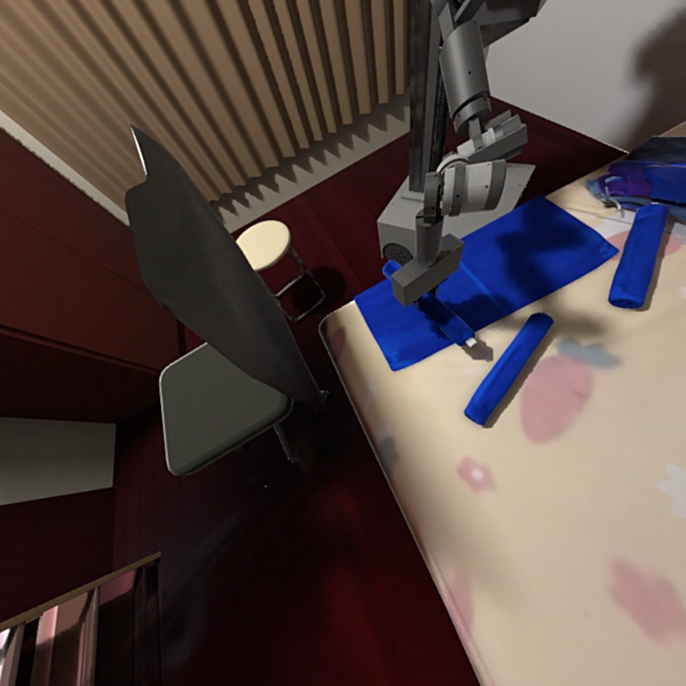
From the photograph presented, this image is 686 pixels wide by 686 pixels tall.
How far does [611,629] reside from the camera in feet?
1.221

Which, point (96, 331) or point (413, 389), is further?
point (96, 331)

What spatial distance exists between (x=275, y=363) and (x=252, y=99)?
1.810m

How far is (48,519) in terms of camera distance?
103.9 cm

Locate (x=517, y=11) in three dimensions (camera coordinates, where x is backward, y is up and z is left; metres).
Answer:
(-0.550, 0.811, -0.427)

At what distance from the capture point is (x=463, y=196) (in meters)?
0.316

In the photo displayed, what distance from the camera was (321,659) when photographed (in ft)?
2.733

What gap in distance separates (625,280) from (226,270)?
0.895 m

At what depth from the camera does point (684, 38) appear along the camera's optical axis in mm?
1024

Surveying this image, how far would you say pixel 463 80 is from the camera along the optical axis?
445mm

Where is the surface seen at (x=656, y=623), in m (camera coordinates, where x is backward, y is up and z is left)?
(-0.365, -0.454, -0.509)

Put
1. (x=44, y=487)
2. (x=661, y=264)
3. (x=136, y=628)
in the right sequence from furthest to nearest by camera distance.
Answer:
(x=44, y=487) → (x=136, y=628) → (x=661, y=264)

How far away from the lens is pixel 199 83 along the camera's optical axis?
1276 millimetres

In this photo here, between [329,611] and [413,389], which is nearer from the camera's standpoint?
[413,389]

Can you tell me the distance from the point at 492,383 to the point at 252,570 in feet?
4.168

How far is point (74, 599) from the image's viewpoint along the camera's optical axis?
87.9 centimetres

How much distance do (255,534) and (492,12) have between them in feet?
6.422
